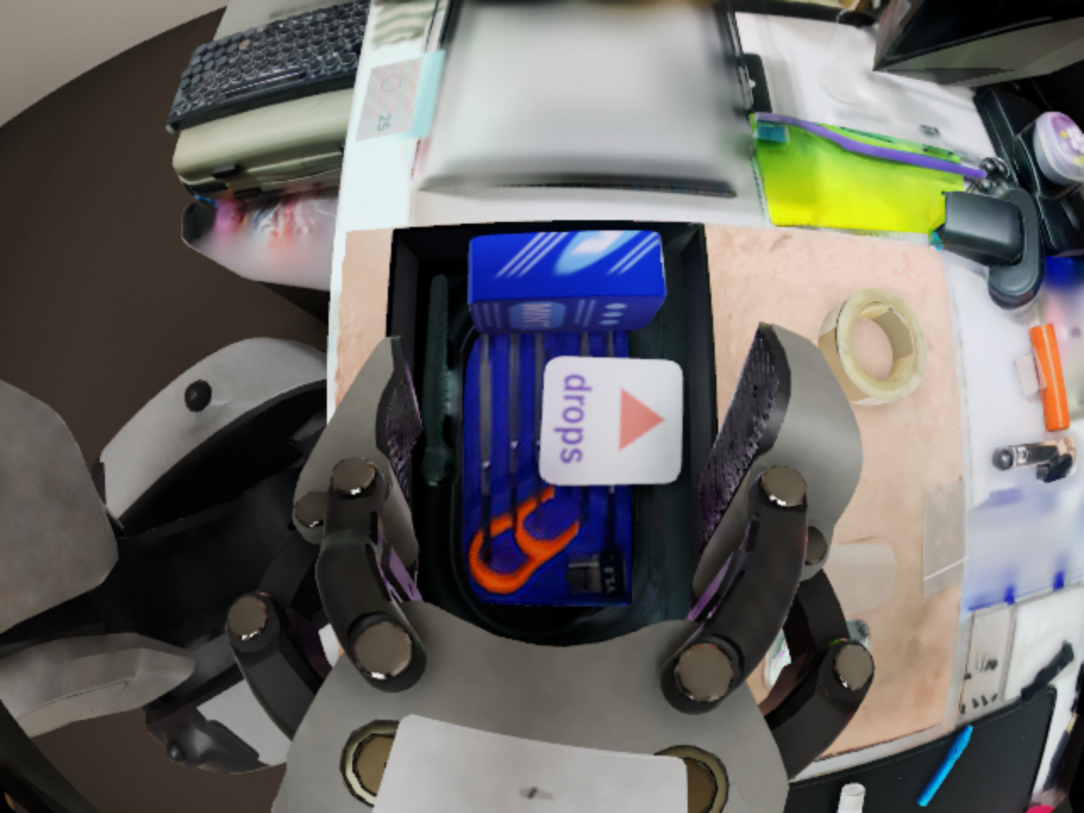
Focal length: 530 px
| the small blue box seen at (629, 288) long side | 7 centimetres. |
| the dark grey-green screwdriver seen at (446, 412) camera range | 20 centimetres. |
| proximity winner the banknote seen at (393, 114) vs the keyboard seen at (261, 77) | The banknote. |
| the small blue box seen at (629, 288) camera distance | 17 centimetres. |
